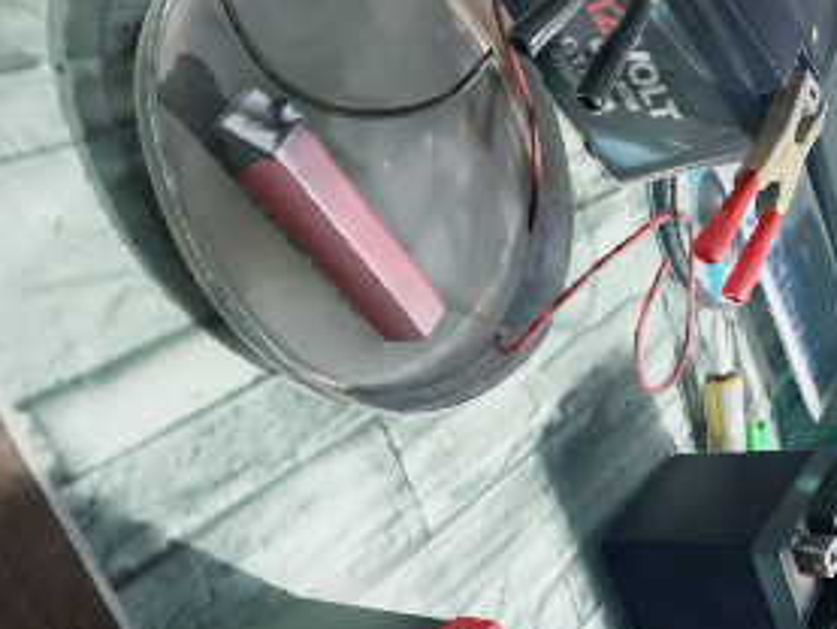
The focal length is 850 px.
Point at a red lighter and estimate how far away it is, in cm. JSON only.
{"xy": [297, 201], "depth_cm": 23.0}
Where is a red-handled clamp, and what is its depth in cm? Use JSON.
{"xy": [765, 158], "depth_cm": 29.7}
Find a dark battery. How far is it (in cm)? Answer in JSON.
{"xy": [717, 576], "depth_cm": 31.9}
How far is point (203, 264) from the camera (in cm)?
20.9
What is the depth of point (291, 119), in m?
0.223
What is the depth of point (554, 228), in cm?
32.2
